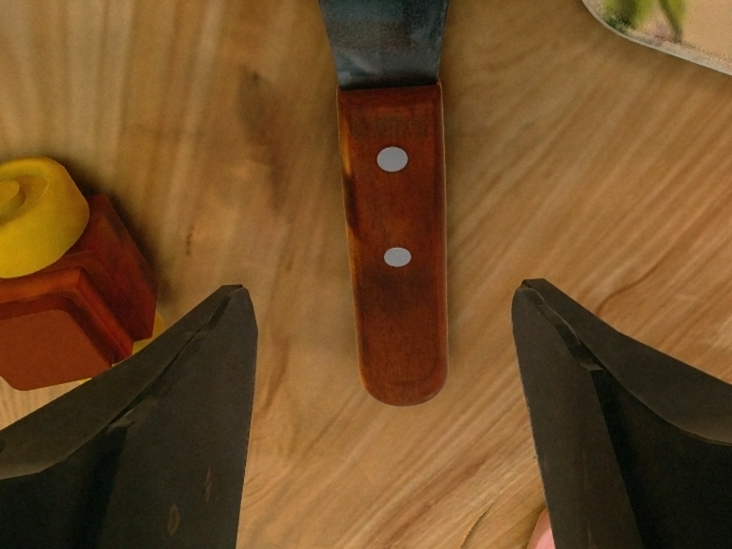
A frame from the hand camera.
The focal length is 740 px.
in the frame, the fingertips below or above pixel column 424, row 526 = above
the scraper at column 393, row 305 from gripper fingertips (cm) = 5.7
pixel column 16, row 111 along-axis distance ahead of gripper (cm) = 4.8
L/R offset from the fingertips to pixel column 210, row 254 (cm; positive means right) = -4.5
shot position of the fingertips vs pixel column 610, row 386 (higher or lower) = higher
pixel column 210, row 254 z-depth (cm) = 20.6
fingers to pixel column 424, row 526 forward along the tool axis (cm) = 1.5
